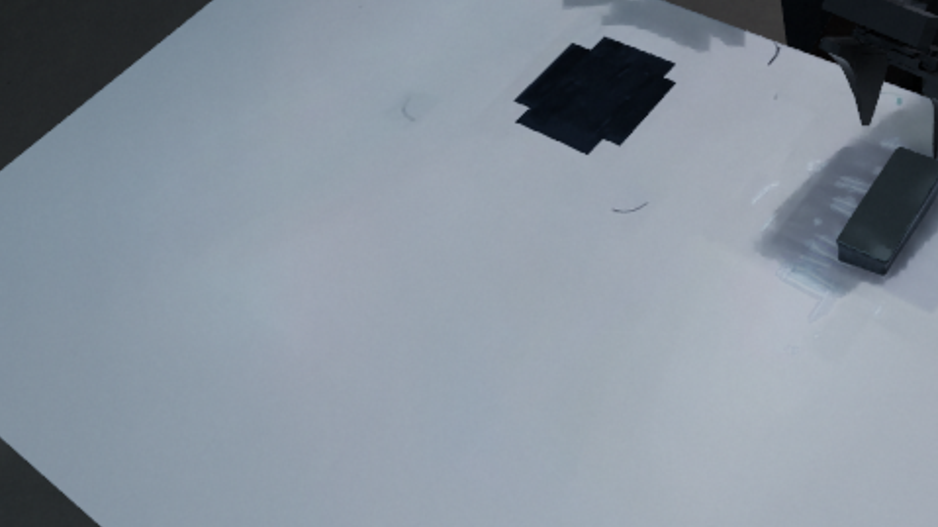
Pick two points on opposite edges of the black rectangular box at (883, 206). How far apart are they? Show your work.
True size ≈ 5.5 cm
Edge pixels: (865, 194), (916, 228)
Size in pixels = sqrt((916 - 865)^2 + (228 - 194)^2) = 61 px
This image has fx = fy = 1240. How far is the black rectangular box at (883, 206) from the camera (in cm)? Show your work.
Depth = focal length * true size / size in pixels = 1240 * 5.5 / 61 = 111.8 cm
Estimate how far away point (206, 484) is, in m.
1.096
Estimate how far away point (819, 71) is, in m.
1.297
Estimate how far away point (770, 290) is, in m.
1.126
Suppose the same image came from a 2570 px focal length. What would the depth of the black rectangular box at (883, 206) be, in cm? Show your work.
Depth = focal length * true size / size in pixels = 2570 * 5.5 / 61 = 231.7 cm
